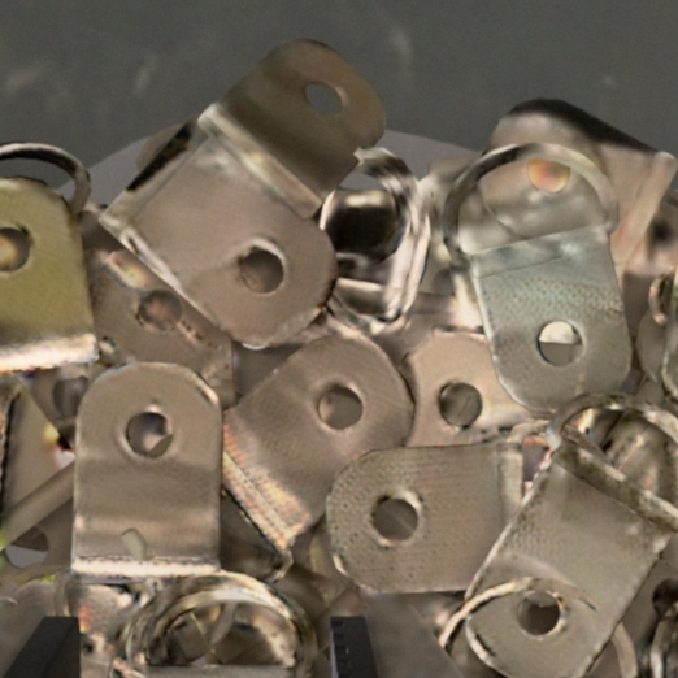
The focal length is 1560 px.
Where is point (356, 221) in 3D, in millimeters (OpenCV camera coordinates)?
(2, -12, 165)

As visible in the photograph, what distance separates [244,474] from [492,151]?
0.134 ft

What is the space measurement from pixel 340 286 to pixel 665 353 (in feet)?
0.109

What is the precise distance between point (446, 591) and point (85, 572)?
0.037 metres

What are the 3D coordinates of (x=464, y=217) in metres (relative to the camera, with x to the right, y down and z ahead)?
(0.013, -0.013, 0.163)

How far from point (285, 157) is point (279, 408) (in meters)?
0.025

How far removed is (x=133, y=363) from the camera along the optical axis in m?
0.149

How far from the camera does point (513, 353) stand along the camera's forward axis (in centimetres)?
15.6

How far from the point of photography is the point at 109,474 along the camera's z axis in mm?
149

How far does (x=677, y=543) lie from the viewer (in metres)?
0.156

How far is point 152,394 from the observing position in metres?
0.150

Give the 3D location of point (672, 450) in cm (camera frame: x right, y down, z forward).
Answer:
(3.3, 1.1, 15.7)

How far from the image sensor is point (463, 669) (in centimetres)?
15.4

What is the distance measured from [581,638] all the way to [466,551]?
0.014 meters

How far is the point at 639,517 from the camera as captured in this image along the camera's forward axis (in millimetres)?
152

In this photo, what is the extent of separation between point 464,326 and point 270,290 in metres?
0.020

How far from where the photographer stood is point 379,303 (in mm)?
161

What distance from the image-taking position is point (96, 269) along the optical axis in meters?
0.155
